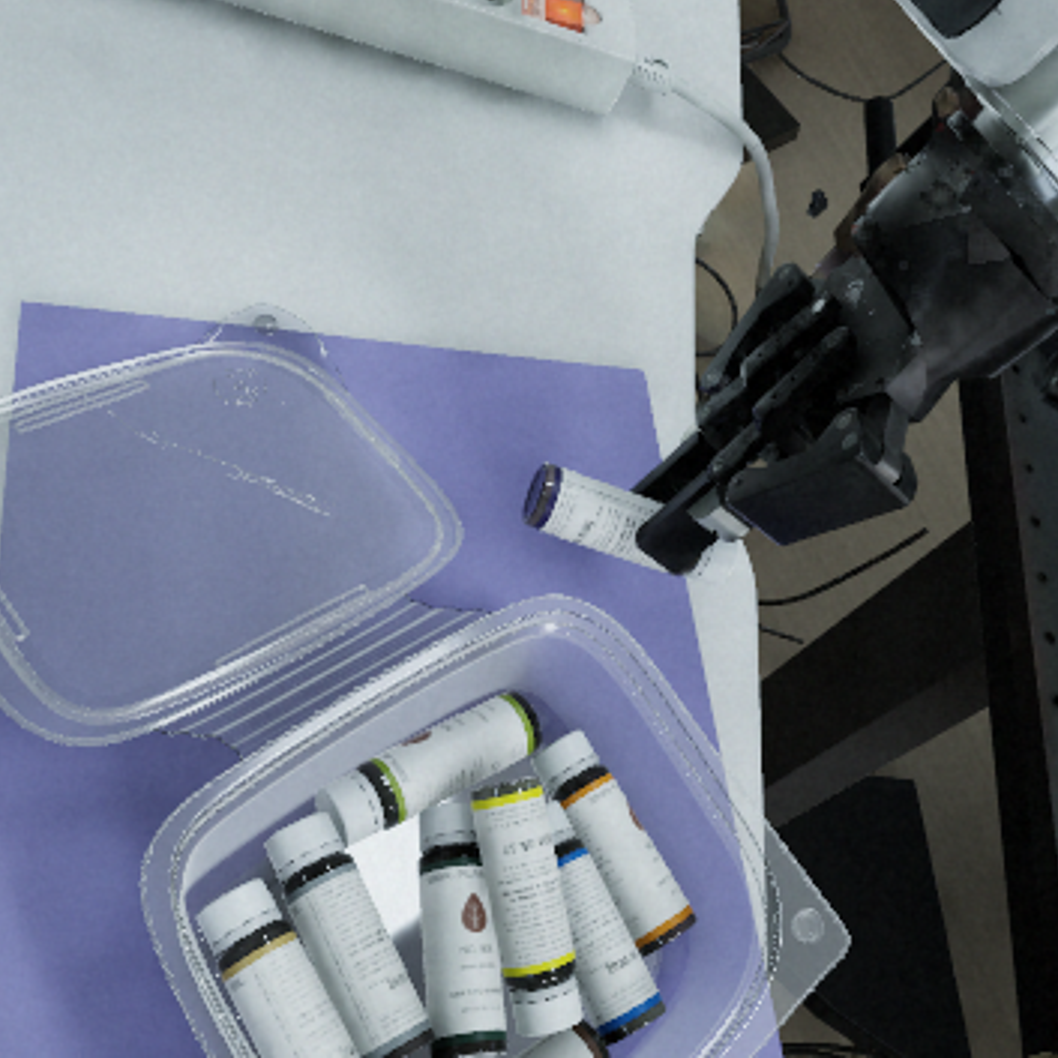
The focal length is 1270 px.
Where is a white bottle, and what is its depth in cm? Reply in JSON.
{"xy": [594, 514], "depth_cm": 44.6}
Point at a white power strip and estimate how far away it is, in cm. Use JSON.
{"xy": [570, 43], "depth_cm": 62.1}
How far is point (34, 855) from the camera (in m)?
0.381
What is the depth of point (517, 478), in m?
0.524
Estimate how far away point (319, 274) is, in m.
0.536
